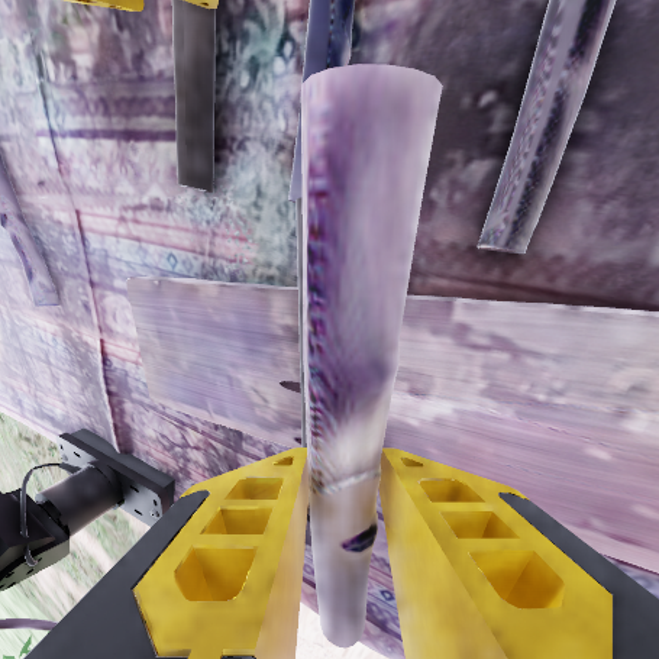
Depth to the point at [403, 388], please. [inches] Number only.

6.2

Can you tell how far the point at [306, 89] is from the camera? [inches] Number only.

1.9

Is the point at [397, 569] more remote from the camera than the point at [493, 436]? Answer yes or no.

No.

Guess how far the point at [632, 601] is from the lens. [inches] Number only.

1.3

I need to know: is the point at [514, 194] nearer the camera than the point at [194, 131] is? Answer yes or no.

Yes.

